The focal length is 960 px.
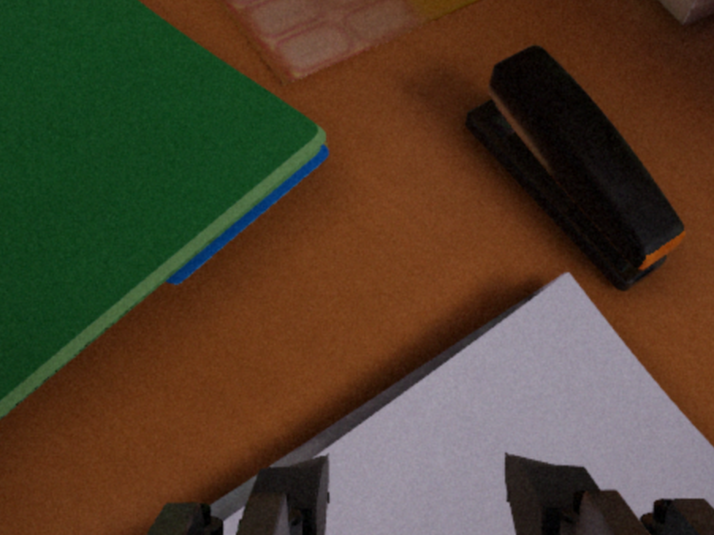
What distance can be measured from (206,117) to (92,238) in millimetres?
81

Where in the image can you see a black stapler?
(543, 132)

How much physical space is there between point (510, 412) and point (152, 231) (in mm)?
169

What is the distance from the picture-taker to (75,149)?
0.44m

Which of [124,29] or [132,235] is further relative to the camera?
[124,29]

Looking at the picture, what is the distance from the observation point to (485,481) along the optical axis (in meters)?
0.39

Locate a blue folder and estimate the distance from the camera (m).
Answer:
[315, 159], 0.442 m

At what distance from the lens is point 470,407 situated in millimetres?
396

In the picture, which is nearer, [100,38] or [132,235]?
[132,235]

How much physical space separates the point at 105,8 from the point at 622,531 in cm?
41.8

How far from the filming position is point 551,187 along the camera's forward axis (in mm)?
473

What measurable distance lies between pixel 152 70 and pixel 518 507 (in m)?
0.33

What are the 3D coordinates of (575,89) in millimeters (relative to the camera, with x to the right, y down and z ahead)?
(104, -84, 450)

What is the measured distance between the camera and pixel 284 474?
19.0 centimetres

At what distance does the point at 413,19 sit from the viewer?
534 millimetres

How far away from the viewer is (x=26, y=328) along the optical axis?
1.268ft

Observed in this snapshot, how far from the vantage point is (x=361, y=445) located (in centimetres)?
38.2

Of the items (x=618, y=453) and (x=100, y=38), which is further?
(x=100, y=38)

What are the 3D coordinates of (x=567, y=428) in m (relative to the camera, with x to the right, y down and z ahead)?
(0.088, 0.067, 0.400)
